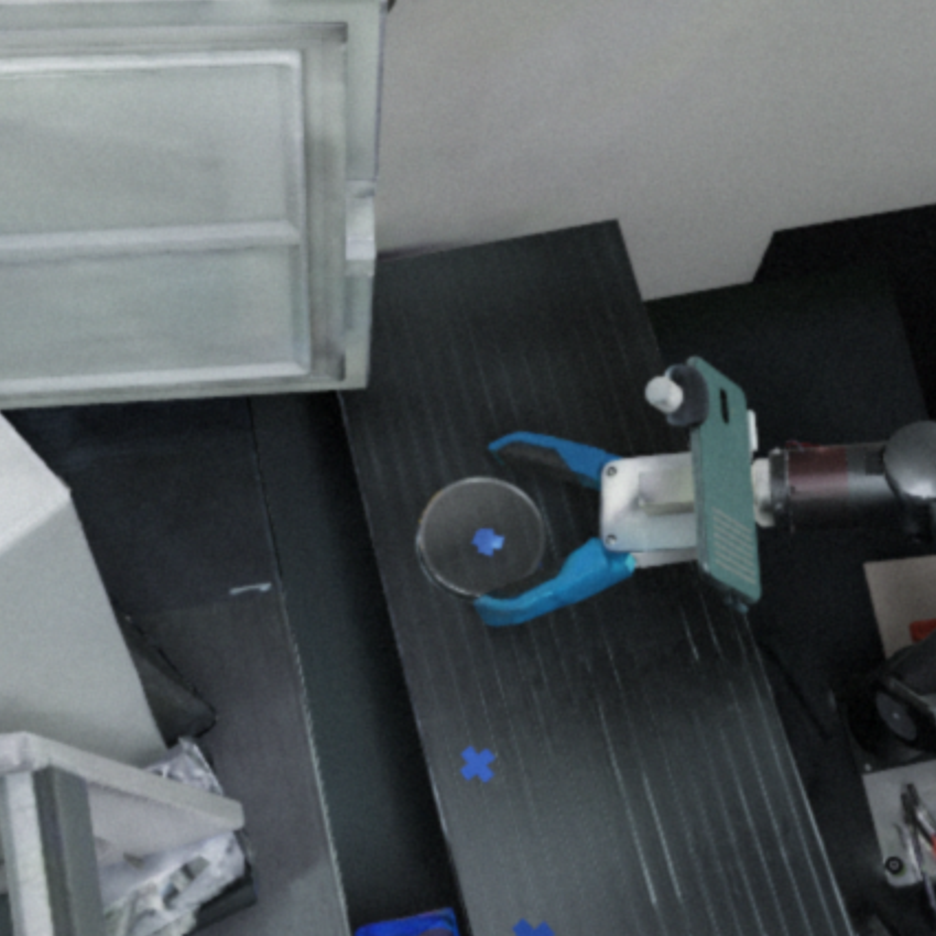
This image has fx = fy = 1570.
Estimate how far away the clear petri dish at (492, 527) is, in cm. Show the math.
Physical span ≈ 9.5 cm
Edges: (421, 562), (536, 507)
Span in the image = √((536 - 421)² + (562 - 507)²) = 127 px
Depth = focal length · physical span / span in the image = 1570 · 9.5 / 127 = 117.4 cm
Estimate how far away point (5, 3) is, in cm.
75.2
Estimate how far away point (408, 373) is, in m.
1.205
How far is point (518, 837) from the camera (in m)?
1.058
